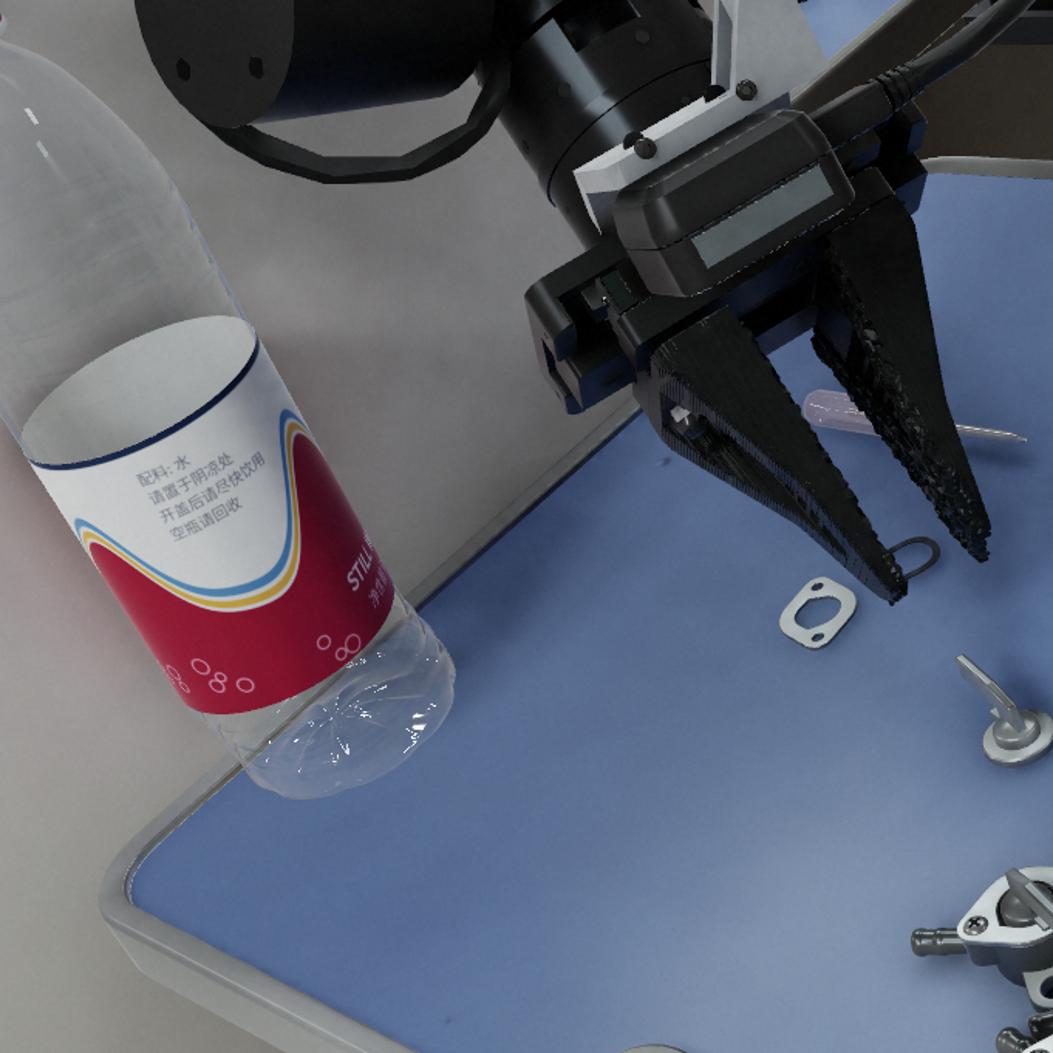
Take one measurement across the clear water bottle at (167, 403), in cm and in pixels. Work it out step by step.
Actual span ≈ 6.2 cm
Edges: (40, 478), (264, 347)
Span in pixels = √((264 − 40)² + (478 − 347)²) = 259 px
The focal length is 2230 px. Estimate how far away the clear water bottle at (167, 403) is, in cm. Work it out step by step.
Distance = focal length × actual span ÷ span in pixels = 2230 × 6.2 ÷ 259 = 53.4 cm
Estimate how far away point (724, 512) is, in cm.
64.8
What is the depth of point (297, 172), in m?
0.53
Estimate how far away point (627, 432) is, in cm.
70.6
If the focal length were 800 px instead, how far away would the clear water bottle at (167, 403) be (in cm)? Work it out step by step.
Distance = focal length × actual span ÷ span in pixels = 800 × 6.2 ÷ 259 = 19.2 cm
